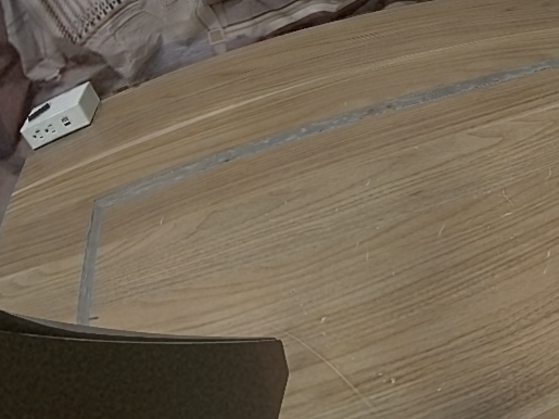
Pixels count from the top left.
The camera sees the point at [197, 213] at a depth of 42 centimetres.
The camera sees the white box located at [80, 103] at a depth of 59 centimetres.
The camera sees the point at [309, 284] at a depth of 33 centimetres.
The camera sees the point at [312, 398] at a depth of 27 centimetres.
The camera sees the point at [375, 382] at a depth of 27 centimetres.
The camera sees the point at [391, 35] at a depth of 55 centimetres.
